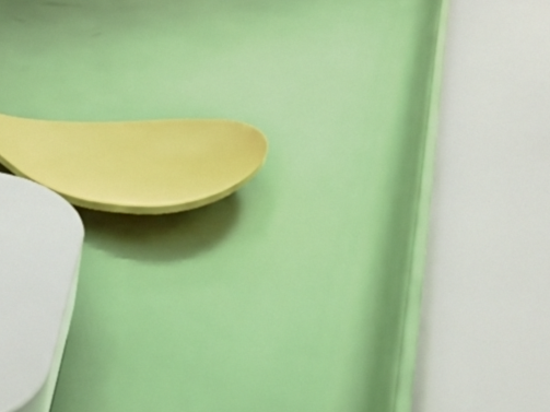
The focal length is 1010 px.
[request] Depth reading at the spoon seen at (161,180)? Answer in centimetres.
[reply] 21.5
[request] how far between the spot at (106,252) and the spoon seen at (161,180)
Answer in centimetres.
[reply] 2.4
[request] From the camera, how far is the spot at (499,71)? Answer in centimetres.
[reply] 30.4
